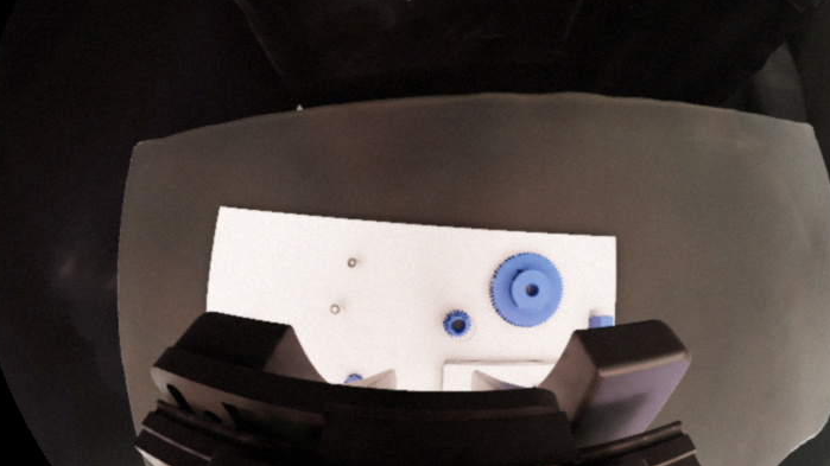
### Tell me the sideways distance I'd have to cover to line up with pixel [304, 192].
4.8 inches to the left.

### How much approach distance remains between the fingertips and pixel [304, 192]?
6.5 inches.

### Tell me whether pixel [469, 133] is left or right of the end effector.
Right.

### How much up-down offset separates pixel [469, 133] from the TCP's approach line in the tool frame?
3.4 inches up.

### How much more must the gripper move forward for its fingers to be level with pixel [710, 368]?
2.3 inches.

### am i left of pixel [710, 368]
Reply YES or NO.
YES.

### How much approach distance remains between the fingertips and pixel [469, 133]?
7.9 inches.

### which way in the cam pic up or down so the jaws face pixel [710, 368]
Down.

